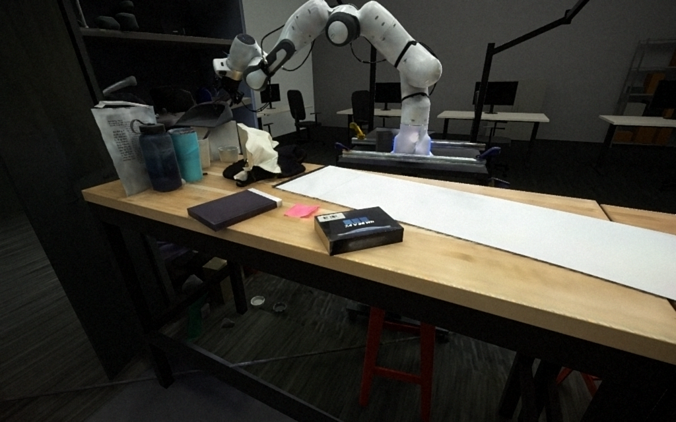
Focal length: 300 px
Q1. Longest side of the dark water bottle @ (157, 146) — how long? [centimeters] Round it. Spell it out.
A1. eighteen centimetres

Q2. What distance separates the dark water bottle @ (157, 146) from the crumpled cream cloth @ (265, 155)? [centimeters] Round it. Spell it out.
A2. thirty-three centimetres

